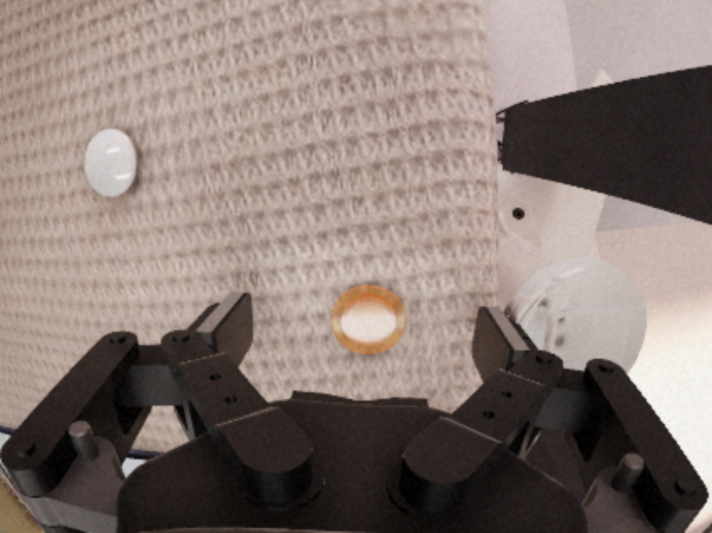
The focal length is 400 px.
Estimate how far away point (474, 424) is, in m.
0.066
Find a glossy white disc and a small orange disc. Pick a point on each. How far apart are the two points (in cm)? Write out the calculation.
Glossy white disc: pixel (118, 163), depth ~ 14.0 cm
Small orange disc: pixel (359, 329), depth ~ 15.6 cm
Gap in the image plane ~ 11.9 cm
Depth gap = 15.6 - 14.0 = 1.6 cm
Total distance = sqrt(gap in the image plane**2 + depth gap**2) = sqrt(11.9**2 + 1.6**2) = 12.0 cm
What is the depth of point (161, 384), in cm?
9.6
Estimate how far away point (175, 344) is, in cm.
9.7
